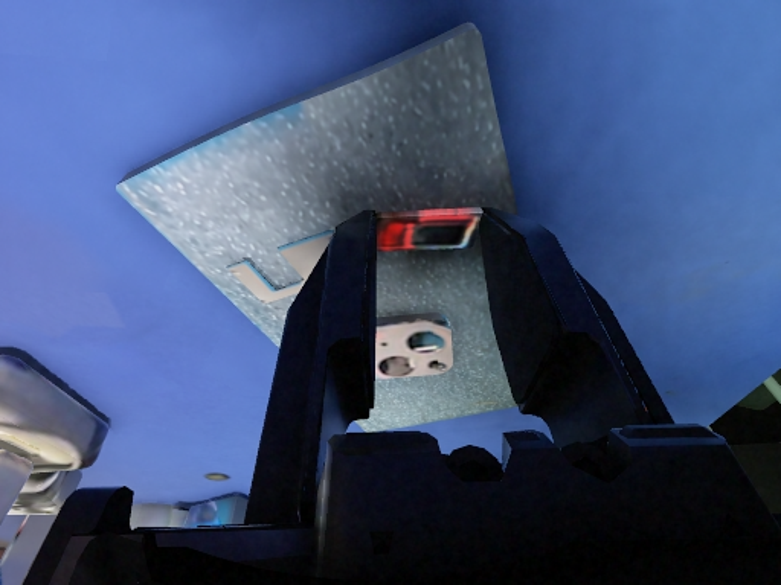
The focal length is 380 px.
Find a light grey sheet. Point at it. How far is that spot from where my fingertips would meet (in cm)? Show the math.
Where the fingertips would meet: at (427, 215), depth ≈ 10.8 cm
Light grey sheet: at (337, 134), depth ≈ 9.3 cm
Forward = object depth - fingertip depth = 9.3 - 10.8 = -1.5 cm
Right of the fingertips ≈ -2.3 cm
Down from the fingertips ≈ -1.7 cm
Straight-line distance = sqrt(forward^2 + right^2 + down^2) = sqrt((-1.5)^2 + (-2.3)^2 + (-1.7)^2) = 3.2 cm
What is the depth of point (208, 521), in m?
0.306
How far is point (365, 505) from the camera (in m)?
0.029
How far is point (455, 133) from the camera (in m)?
0.094
